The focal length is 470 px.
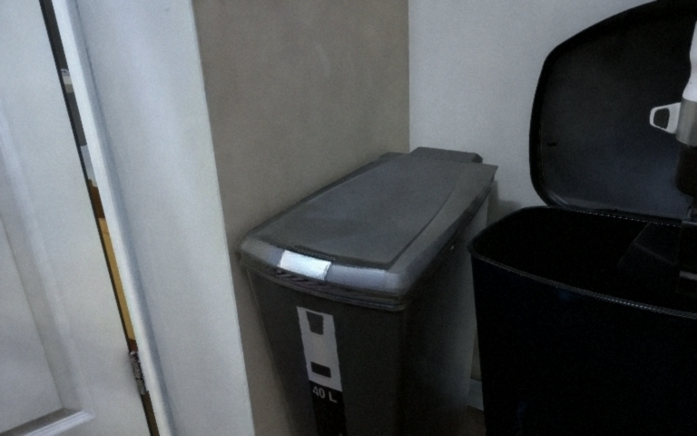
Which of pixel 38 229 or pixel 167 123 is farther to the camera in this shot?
pixel 38 229

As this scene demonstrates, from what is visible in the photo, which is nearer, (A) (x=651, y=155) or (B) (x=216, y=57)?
(B) (x=216, y=57)

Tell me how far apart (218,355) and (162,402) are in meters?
0.23

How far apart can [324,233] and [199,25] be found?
11.40 inches

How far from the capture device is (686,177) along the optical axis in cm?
52.0

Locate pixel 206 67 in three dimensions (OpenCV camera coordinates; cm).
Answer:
(-16.9, -17.9, 56.4)

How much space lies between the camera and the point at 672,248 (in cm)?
57.7

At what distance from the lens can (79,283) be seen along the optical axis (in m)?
0.80

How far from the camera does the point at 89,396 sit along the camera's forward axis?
2.822ft

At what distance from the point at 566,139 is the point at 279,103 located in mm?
479

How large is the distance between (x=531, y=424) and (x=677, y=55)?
0.56 meters

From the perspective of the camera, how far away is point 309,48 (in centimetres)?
71.2

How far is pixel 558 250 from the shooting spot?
789 millimetres

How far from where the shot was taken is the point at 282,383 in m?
0.73

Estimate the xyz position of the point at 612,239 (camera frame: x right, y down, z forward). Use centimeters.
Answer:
(40.4, 3.3, 72.7)

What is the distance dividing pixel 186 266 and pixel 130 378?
34.7cm

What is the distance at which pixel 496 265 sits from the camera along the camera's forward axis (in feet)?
1.97

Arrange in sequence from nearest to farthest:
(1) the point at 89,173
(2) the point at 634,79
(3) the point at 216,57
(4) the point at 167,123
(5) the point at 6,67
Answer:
(3) the point at 216,57 → (4) the point at 167,123 → (5) the point at 6,67 → (2) the point at 634,79 → (1) the point at 89,173

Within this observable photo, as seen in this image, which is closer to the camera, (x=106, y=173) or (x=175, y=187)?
(x=175, y=187)

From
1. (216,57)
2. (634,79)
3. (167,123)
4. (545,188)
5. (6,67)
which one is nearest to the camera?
(216,57)

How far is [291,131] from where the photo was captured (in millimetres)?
708

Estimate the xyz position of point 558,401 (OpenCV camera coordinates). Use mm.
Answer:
(266, 233, 601)

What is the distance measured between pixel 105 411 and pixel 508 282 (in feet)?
2.52
